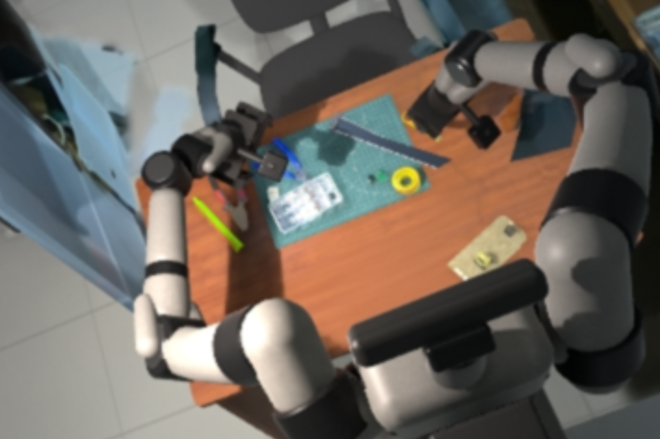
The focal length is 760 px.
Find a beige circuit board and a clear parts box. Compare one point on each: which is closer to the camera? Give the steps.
Beige circuit board: at (489, 257), depth ~ 129.6 cm
Clear parts box: at (316, 194), depth ~ 142.9 cm
Compare the depths: 129.6 < 142.9
Answer: beige circuit board
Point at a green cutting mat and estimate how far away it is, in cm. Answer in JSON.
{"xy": [369, 201], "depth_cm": 140.3}
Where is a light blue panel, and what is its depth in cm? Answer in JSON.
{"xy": [36, 173], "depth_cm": 162.7}
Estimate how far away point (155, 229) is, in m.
1.113
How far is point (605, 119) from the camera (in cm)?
79.6
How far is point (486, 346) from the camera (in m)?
0.664
